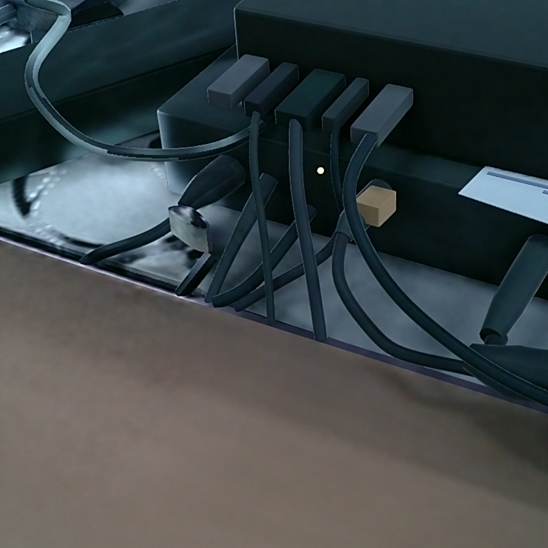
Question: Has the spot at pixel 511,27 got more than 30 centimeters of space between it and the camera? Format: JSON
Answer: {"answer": true}

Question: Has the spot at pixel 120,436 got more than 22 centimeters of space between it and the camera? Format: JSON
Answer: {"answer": true}

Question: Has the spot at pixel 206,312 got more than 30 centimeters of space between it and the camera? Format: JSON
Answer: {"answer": true}

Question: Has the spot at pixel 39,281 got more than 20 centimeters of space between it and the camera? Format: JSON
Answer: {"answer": true}

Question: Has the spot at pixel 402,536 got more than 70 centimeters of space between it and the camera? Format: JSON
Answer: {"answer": false}

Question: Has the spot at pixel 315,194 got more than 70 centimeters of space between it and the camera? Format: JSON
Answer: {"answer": false}

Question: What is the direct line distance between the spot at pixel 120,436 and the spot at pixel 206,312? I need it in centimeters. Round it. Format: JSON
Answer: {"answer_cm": 7}

